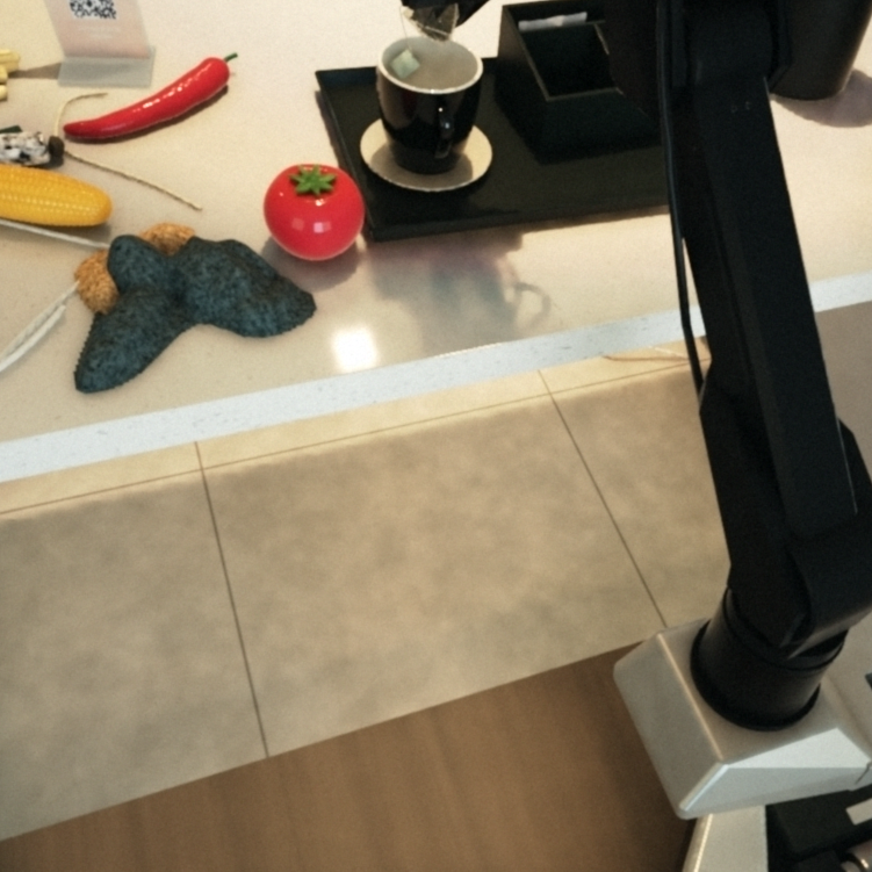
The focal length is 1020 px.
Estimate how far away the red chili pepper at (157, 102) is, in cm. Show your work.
Physical size ≈ 15.0 cm
Edge pixels: (82, 138), (229, 69)
Size in the image = √((229 - 82)² + (138 - 69)²) = 162 px
Depth = focal length × physical size / size in the image = 1020 × 15.0 / 162 = 94.4 cm
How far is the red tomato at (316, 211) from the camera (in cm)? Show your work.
Physical size ≈ 7.9 cm
Edge pixels: (262, 211), (364, 211)
Size in the image = 364 - 262 = 102 px
Depth = focal length × physical size / size in the image = 1020 × 7.9 / 102 = 79.0 cm
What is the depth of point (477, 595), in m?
1.56
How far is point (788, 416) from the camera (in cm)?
56.3
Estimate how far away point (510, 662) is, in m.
1.49
